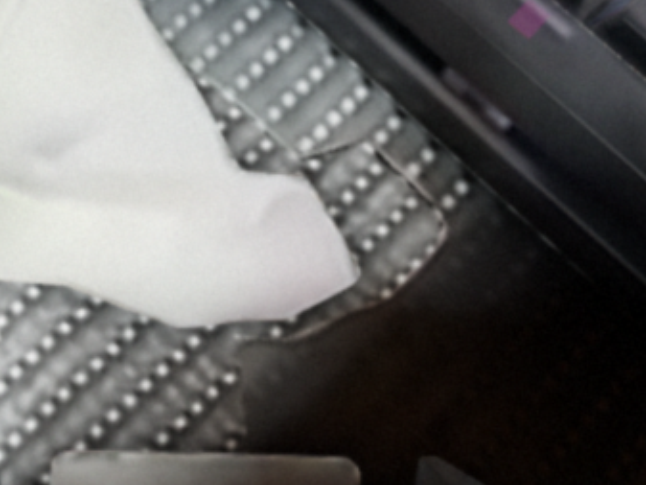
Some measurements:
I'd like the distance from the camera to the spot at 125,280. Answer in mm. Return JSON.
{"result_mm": 134}
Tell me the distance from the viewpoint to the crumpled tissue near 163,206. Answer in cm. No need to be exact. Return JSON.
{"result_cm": 14}
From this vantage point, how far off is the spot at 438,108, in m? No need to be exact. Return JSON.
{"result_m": 0.14}
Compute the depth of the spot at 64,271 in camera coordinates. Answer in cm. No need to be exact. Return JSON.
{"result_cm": 13}
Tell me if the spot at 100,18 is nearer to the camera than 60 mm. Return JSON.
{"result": false}
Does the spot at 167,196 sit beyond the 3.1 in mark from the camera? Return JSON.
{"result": true}
